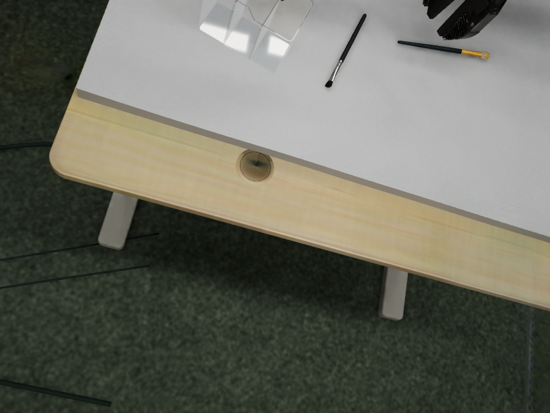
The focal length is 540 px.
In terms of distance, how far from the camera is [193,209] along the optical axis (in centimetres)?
69.5

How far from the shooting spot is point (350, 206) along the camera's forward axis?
29.68 inches

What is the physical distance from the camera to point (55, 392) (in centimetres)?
114.0

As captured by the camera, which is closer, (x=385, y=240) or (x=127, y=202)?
(x=385, y=240)

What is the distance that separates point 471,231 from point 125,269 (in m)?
0.795

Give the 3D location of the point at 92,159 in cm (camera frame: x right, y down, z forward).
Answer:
(-23.0, -6.0, 68.0)

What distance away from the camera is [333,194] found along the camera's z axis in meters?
0.753

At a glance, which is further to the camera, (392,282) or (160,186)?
(392,282)

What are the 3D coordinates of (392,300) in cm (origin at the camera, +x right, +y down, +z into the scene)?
(29.9, 23.9, 137.5)

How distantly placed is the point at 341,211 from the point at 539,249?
1.048 ft

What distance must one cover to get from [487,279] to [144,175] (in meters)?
0.503

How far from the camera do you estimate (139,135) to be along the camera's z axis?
0.706 m

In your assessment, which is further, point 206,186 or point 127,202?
point 127,202

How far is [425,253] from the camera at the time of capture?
0.764 metres

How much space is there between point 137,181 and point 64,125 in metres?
0.116

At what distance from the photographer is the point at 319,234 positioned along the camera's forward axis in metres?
0.730

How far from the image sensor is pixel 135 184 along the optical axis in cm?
68.5
